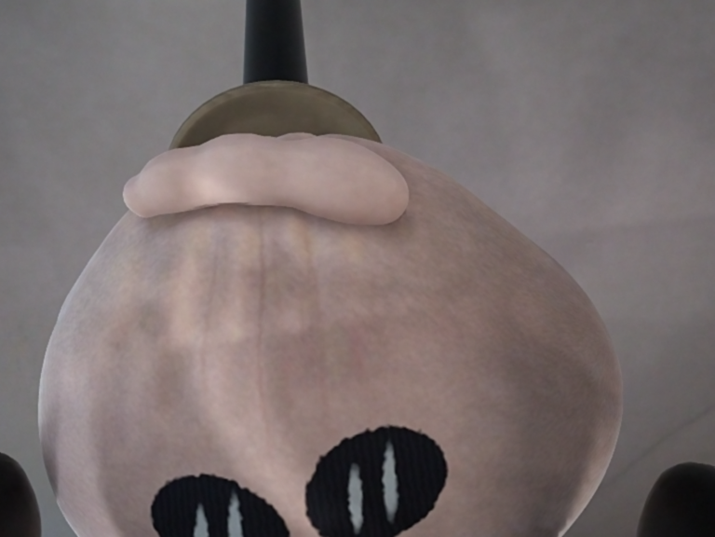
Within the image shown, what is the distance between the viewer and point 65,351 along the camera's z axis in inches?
4.38

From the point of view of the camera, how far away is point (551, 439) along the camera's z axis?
10.6 cm

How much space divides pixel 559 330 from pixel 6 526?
8.1 cm

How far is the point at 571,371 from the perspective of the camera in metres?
0.110

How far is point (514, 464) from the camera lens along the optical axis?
103 mm

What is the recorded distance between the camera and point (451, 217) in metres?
0.108

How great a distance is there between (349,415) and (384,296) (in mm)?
15

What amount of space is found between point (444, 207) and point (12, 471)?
7.4cm

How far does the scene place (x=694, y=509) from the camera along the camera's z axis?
106 mm

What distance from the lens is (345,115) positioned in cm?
15.0

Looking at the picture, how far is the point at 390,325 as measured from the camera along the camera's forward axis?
0.098 metres

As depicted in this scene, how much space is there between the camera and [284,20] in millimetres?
203

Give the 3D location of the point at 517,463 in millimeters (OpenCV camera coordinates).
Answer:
(21, 26, 104)

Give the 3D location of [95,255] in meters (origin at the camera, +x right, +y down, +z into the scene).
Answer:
(-0.039, -0.002, 0.116)

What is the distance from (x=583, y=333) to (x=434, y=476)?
0.033 meters

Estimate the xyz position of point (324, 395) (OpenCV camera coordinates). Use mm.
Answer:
(-4, 15, 96)

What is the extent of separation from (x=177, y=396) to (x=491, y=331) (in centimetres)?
4.1

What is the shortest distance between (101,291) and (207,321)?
20mm
